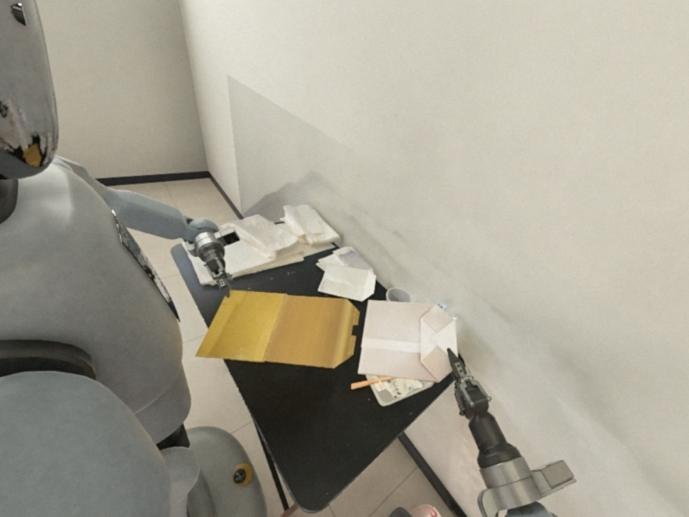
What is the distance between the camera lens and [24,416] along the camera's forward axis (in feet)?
0.491

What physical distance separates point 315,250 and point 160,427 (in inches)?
33.20

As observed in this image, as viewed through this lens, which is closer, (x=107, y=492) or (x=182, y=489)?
(x=107, y=492)

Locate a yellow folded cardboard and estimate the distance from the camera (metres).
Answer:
(307, 331), 0.627 metres

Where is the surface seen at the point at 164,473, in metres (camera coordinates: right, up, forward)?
(-0.122, -0.148, 0.187)

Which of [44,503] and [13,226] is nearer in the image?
[44,503]

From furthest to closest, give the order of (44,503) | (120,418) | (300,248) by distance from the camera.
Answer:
(300,248) → (120,418) → (44,503)

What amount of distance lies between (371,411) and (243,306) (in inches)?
16.61

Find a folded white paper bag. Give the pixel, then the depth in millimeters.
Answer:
(411, 350), 560 millimeters

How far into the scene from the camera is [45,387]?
16.9cm

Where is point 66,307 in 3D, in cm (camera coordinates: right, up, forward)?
(-20.6, -3.8, 21.4)

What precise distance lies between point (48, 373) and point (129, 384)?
0.126 m

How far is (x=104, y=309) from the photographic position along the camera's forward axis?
24.0 centimetres

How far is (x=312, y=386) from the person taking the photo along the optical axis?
0.713 m

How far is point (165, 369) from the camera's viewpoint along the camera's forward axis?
13.16 inches

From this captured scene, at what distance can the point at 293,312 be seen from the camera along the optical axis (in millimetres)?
666

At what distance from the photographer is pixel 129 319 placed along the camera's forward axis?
0.266m

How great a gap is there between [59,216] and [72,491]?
21.0 cm

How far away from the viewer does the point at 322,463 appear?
22.84 inches
